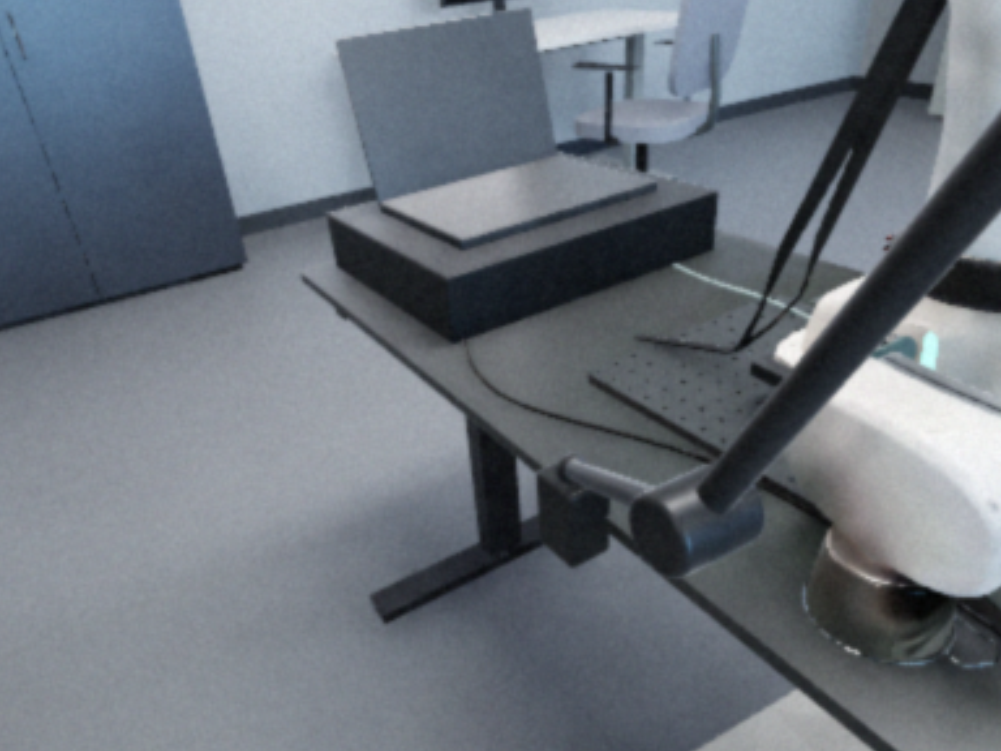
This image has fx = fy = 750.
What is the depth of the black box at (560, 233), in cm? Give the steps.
Real size ~ 51.2 cm
Edge pixels: (365, 284), (718, 193)
Apparent size = sqrt((718 - 365)**2 + (284 - 193)**2) = 365 px
Distance = focal length * real size / apparent size = 750 * 51.2 / 365 = 105.2 cm
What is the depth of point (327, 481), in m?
1.91
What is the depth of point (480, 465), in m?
1.44
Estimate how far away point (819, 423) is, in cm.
48.6
